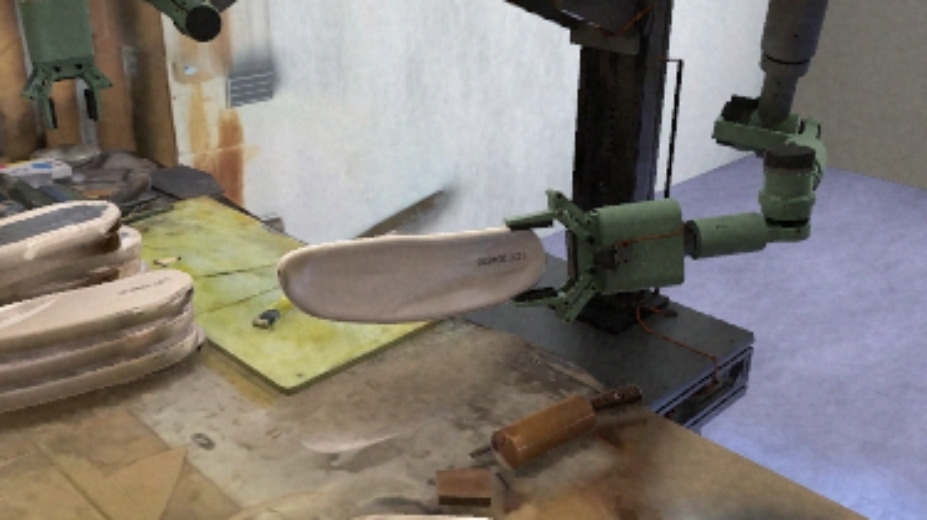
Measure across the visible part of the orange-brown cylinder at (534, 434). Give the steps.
Real size ~ 11.3 cm
Edges: (494, 455), (591, 406)
Size in pixels = sqrt((591 - 494)**2 + (455 - 406)**2) = 109 px
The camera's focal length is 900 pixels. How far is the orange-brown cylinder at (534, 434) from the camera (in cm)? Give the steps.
Distance from the camera = focal length * real size / size in pixels = 900 * 11.3 / 109 = 93.3 cm
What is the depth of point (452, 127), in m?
2.645
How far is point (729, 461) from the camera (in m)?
0.891
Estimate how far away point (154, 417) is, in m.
0.951
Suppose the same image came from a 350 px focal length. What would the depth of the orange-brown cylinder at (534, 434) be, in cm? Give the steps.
Distance from the camera = focal length * real size / size in pixels = 350 * 11.3 / 109 = 36.3 cm
